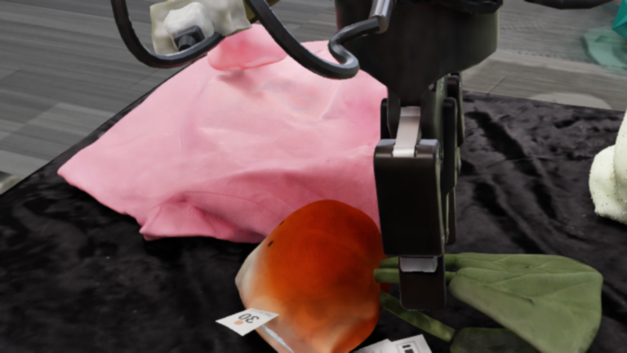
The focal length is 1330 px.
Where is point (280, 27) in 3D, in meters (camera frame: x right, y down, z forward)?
(-0.011, -0.051, 0.456)

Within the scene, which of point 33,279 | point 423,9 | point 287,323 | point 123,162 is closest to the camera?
point 423,9

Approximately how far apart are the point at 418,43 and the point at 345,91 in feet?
1.032

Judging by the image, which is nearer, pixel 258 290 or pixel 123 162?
pixel 258 290

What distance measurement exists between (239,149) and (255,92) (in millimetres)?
65

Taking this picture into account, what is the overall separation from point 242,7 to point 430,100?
0.100m

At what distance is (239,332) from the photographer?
25.26 inches

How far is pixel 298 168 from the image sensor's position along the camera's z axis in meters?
0.784

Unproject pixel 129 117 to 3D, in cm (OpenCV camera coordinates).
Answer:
(-12.6, -4.1, 91.2)

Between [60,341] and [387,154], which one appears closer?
[387,154]

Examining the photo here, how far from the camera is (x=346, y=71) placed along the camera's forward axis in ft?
1.612

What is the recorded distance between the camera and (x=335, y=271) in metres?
0.653

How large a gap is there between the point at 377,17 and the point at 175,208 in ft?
1.018

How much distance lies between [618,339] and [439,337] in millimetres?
92

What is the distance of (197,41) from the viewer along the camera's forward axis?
533mm

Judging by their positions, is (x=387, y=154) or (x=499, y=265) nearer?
(x=387, y=154)

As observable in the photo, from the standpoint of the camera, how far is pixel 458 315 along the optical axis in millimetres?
711

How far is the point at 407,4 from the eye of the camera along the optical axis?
0.572 metres

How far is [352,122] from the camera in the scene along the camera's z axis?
0.871 metres

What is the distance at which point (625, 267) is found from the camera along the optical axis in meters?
0.734

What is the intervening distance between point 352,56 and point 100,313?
0.954 feet

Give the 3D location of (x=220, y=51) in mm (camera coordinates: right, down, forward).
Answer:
(-60, -82, 867)

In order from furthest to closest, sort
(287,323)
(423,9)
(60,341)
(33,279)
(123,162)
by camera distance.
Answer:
1. (123,162)
2. (33,279)
3. (60,341)
4. (287,323)
5. (423,9)
